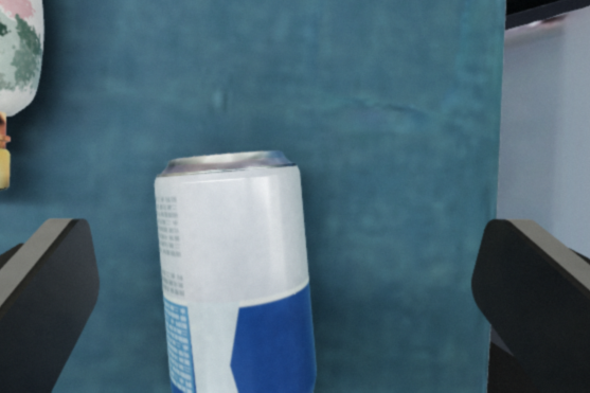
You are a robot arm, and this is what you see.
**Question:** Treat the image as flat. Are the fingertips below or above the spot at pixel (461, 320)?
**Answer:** above

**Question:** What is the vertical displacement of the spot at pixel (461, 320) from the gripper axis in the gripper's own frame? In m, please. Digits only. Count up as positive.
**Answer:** -0.11

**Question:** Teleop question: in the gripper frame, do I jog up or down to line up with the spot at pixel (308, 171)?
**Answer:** down

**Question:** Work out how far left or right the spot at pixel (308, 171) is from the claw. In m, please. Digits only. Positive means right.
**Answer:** 0.02

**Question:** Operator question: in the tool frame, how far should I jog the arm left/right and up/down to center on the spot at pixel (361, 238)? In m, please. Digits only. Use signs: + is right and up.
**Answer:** (0.05, -0.07)

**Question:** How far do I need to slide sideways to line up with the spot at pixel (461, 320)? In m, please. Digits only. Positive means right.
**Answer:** 0.11

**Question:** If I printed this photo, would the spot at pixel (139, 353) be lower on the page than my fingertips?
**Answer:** yes

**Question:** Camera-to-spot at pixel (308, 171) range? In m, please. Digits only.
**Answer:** 0.21

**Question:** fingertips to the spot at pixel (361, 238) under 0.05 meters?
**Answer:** no

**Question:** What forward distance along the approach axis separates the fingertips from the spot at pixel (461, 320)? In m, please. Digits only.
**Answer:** 0.09

